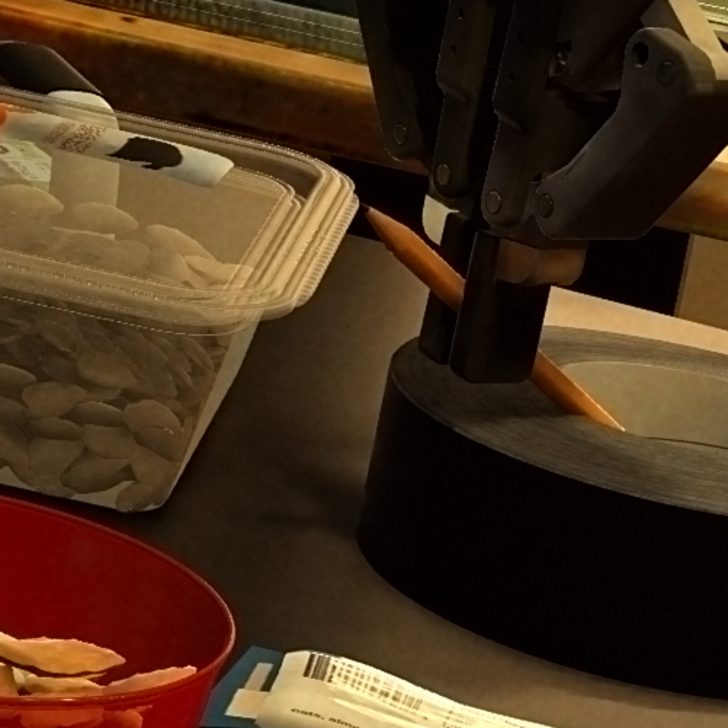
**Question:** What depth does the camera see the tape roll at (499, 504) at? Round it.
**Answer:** 93 centimetres

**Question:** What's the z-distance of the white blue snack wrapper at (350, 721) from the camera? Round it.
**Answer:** 83 centimetres

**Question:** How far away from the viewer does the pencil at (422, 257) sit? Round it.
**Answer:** 91 centimetres

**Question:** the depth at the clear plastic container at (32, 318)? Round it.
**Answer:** 96 centimetres

